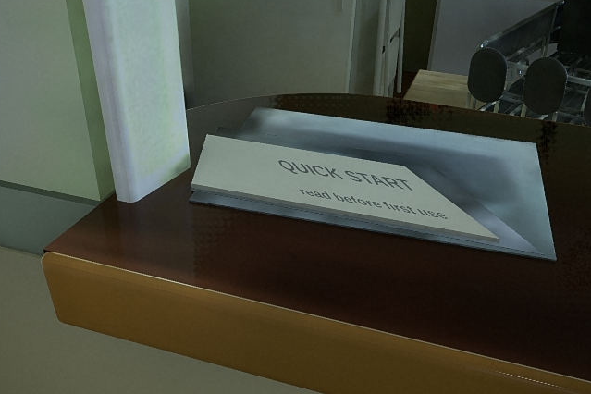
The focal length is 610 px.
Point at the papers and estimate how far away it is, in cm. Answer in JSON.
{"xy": [393, 159], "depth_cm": 34.6}
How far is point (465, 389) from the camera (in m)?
0.221
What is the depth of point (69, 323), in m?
0.276
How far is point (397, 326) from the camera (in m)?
0.228
